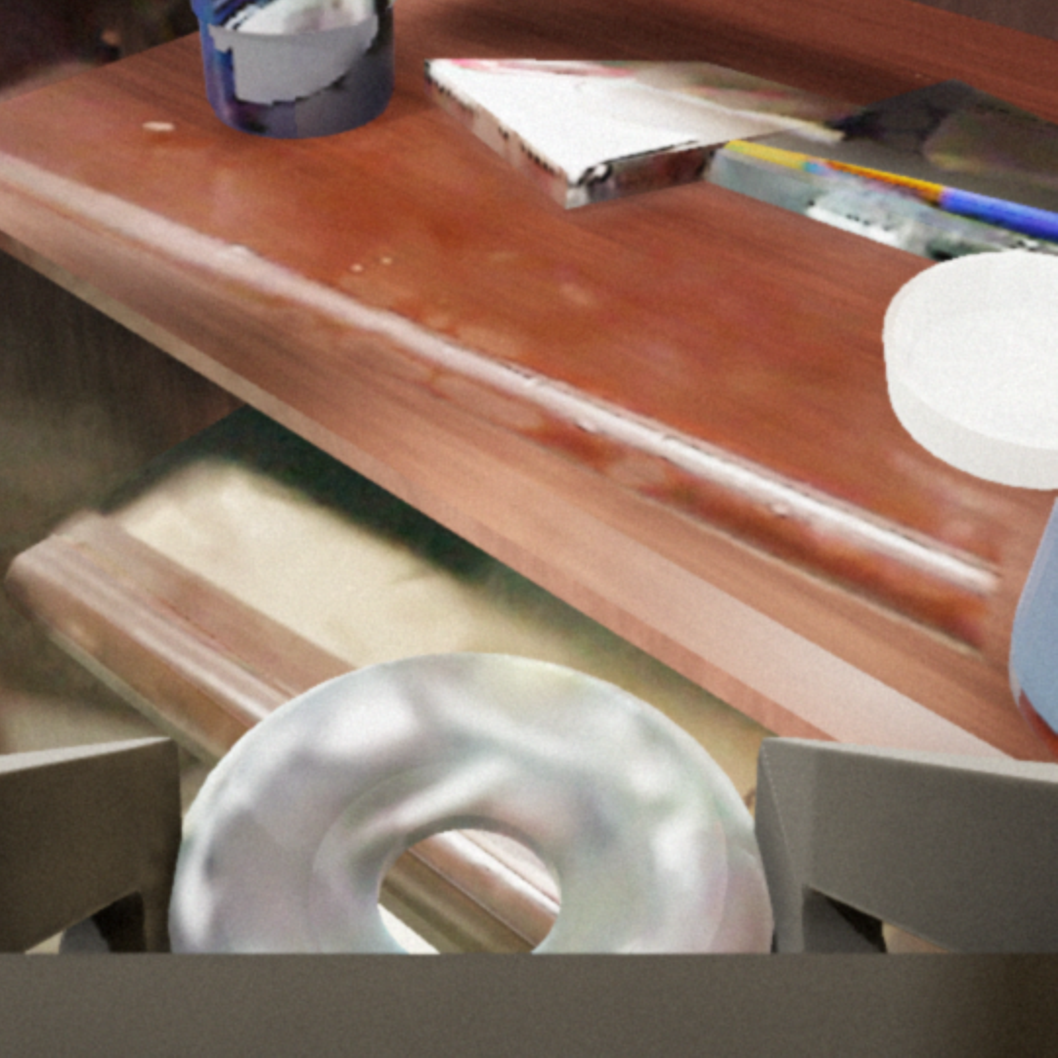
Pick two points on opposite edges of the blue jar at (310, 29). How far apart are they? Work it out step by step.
Real size ≈ 7.1 cm
Edges: (199, 29), (395, 29)
Size in pixels = 395 - 199 = 196 px
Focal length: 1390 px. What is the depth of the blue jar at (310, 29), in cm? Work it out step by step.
Depth = focal length · real size / size in pixels = 1390 · 7.1 / 196 = 50.4 cm
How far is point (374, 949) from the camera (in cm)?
10.8
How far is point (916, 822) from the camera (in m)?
0.078
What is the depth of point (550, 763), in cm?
12.1
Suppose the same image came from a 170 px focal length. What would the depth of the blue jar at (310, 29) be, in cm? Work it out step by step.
Depth = focal length · real size / size in pixels = 170 · 7.1 / 196 = 6.2 cm
